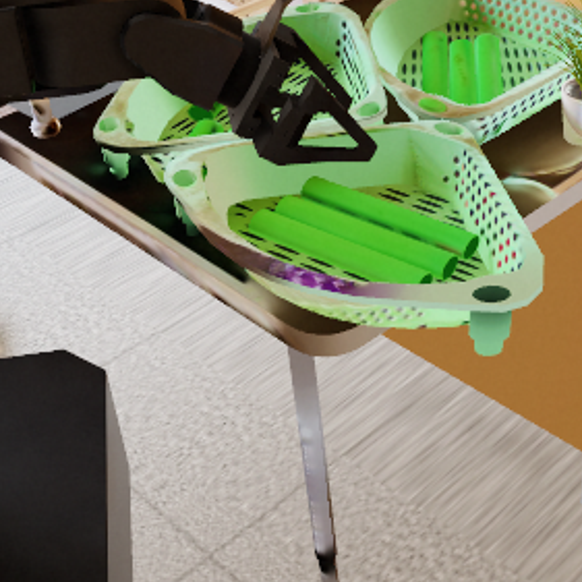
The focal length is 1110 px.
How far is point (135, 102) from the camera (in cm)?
121.2
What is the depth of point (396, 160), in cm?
114.0
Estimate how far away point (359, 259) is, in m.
1.012
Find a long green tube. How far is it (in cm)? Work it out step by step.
Pixel: (359, 235)
Endpoints: (277, 205), (455, 269)
Size in the image = √((455 − 277)² + (269 − 205)²) = 189 px
Real size ≈ 19.1 cm
Depth = focal length × real size / size in the image = 1110 × 19.1 / 189 = 112.2 cm
